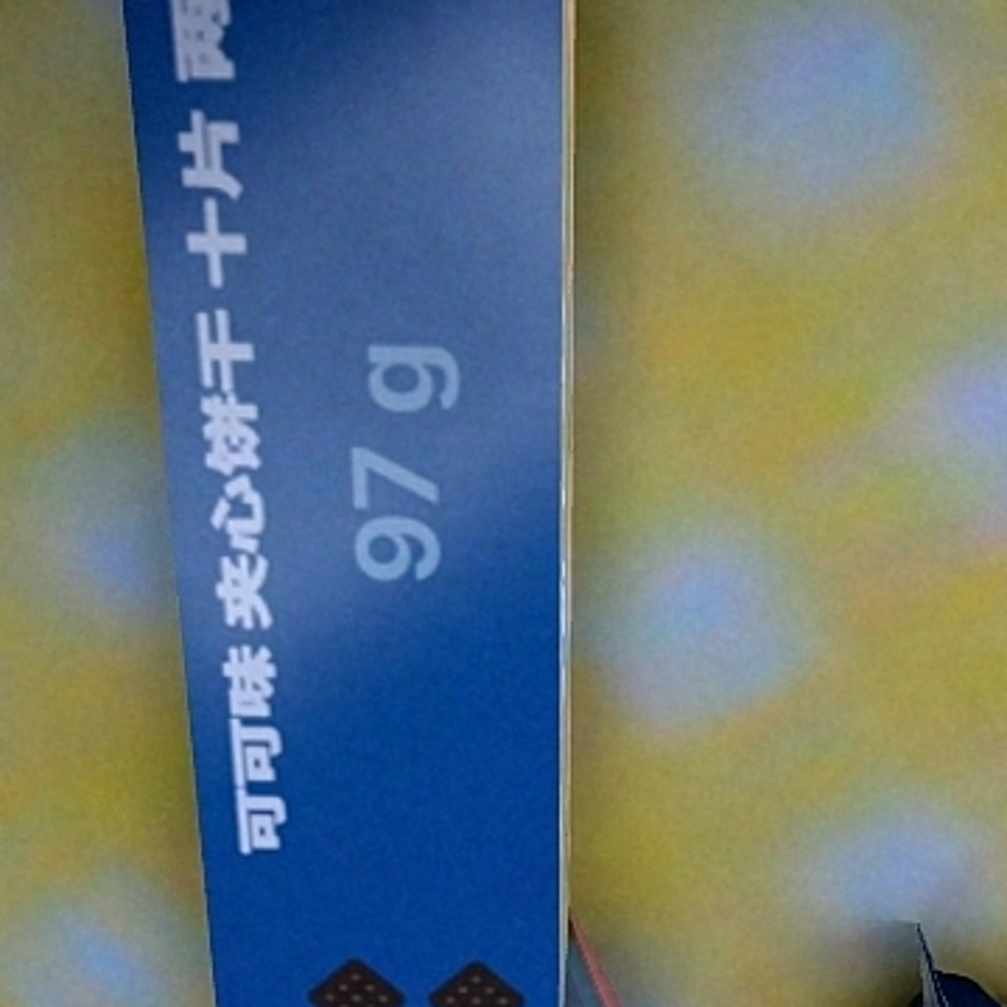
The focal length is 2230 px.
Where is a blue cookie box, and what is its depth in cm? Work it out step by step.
Position in the image: (437, 541)
Edges: (181, 641), (570, 615)
Apparent size = √((570 − 181)² + (641 − 615)²) = 390 px
Physical size ≈ 4.7 cm
Depth = focal length × physical size ÷ apparent size = 2230 × 4.7 ÷ 390 = 26.9 cm
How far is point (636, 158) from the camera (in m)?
0.289
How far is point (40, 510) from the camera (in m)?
0.315
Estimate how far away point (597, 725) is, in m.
0.331
